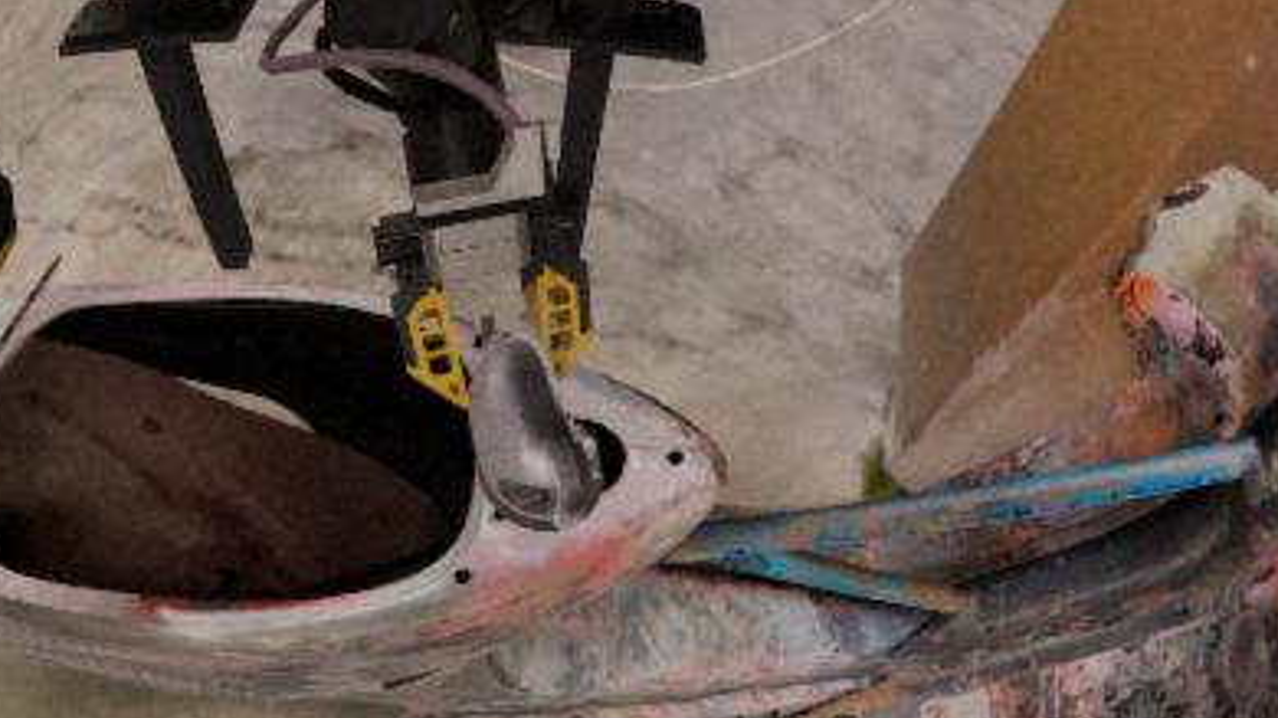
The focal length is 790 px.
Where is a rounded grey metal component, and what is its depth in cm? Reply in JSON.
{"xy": [522, 418], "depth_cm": 36.3}
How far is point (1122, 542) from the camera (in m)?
0.649
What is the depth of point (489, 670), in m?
0.717
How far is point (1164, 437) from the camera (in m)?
0.681
